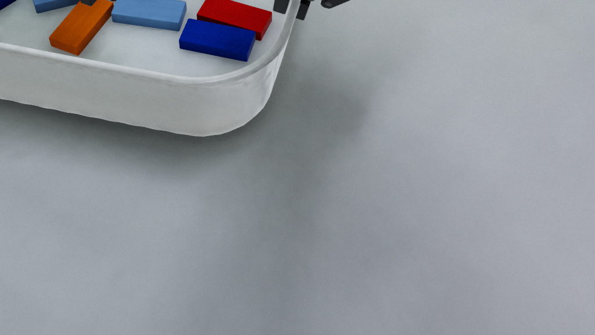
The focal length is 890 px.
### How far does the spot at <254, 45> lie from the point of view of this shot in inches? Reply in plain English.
21 inches.

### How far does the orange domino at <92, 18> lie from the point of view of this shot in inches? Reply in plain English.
21 inches.

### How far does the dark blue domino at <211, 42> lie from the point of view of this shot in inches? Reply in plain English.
21 inches.

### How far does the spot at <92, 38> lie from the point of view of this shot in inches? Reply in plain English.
21 inches.

